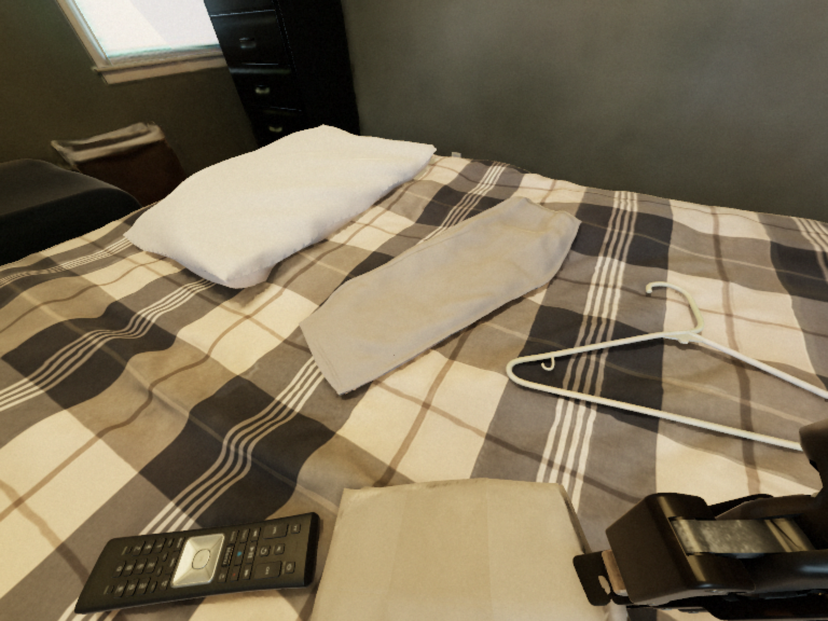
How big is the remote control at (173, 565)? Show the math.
True span ≈ 18.9 cm
Opposite edges: (88, 576), (317, 548)
Apparent span = √((317 - 88)² + (576 - 548)²) = 231 px
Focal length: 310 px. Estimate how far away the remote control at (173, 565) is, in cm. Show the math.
Depth = focal length × true span / apparent span = 310 × 18.9 / 231 = 25.4 cm
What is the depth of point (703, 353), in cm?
39.3
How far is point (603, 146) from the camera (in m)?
1.588
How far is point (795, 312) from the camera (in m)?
0.422
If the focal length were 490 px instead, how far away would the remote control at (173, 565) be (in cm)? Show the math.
Depth = focal length × true span / apparent span = 490 × 18.9 / 231 = 40.1 cm
